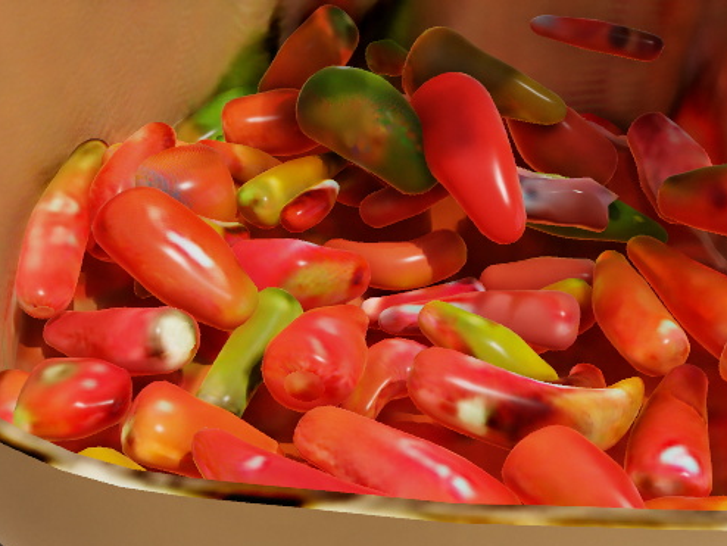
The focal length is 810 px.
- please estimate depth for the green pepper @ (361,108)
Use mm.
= 371
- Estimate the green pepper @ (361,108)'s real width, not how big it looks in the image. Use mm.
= 39
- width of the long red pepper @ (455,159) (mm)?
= 37
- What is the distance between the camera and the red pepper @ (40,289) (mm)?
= 327
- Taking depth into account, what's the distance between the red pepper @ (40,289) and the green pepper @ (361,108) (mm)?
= 160
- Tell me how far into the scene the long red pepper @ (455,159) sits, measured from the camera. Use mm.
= 357
